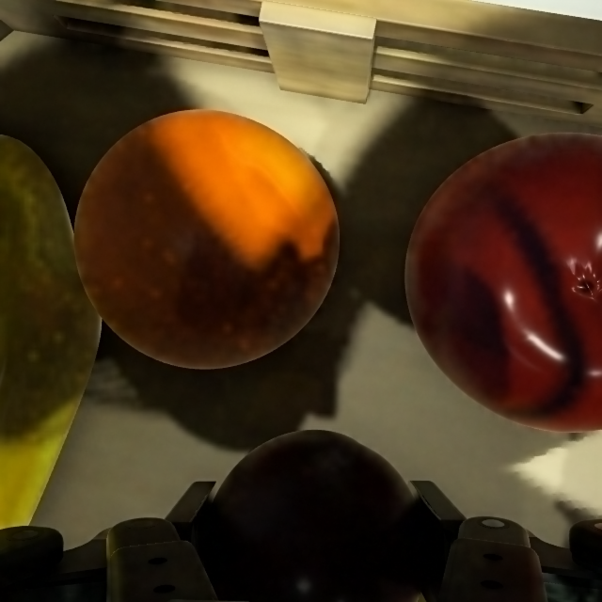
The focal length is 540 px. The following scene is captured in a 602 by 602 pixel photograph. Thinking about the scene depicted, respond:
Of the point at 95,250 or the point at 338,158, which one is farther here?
the point at 338,158

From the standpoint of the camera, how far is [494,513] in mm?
185

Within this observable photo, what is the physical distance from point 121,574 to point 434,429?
138mm

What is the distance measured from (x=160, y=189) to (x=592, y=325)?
0.098 metres

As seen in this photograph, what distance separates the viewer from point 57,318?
0.166 meters

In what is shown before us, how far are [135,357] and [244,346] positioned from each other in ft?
0.239

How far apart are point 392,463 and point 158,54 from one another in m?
0.166

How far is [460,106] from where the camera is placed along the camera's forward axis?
185 mm

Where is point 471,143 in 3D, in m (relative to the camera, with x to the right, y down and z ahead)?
(0.058, -0.054, 0.185)

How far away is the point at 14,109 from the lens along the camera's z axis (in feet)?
0.650

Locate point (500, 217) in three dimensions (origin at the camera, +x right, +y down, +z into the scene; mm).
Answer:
(43, -18, 118)

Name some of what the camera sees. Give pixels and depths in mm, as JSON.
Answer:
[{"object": "orange ball", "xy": [196, 244], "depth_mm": 120}]

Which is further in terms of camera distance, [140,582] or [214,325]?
[214,325]

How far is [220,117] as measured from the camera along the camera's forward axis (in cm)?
13.5

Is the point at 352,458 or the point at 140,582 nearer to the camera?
the point at 140,582

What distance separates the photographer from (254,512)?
0.369 feet

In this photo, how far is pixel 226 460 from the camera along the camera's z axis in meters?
0.193

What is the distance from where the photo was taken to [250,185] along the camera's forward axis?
0.124m
